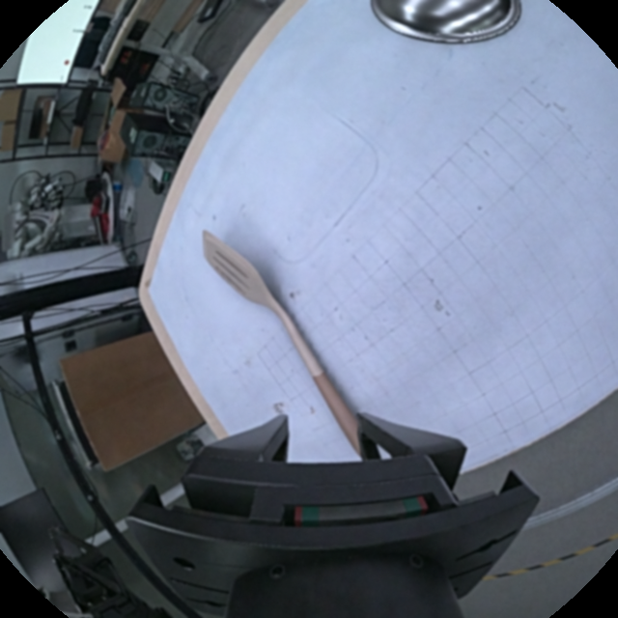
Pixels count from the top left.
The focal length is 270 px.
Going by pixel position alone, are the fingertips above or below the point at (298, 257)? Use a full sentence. The fingertips appear below the point at (298, 257) in the image.
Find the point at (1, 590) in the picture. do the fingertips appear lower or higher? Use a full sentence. In the picture, the fingertips appear higher than the point at (1, 590).
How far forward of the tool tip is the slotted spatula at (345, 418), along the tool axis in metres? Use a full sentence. Measured along the approach axis, the fingertips are short of the slotted spatula by 0.107 m.
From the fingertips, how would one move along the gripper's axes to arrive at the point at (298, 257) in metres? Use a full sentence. Relative to the gripper's fingertips, the point at (298, 257) is positioned 0.018 m to the left, 0.096 m up and 0.138 m forward.
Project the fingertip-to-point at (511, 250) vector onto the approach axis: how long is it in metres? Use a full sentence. The forward offset of the point at (511, 250) from the gripper's fingertips along the tool axis is 0.030 m.
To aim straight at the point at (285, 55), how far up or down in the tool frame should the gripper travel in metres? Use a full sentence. Relative to where the jaws point in the wrist view, the point at (285, 55) is 0.336 m up.
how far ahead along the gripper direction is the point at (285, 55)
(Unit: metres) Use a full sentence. The approach depth from the fingertips to the point at (285, 55) is about 0.115 m.
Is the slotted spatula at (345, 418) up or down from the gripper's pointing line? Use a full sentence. In the tool frame, the vertical direction toward the slotted spatula at (345, 418) is down.
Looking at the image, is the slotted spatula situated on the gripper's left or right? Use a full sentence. Relative to the end effector, the slotted spatula falls on the right.
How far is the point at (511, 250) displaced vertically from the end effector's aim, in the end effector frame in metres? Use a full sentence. The tool-frame vertical offset from the gripper line to the point at (511, 250) comes out to 0.103 m up.
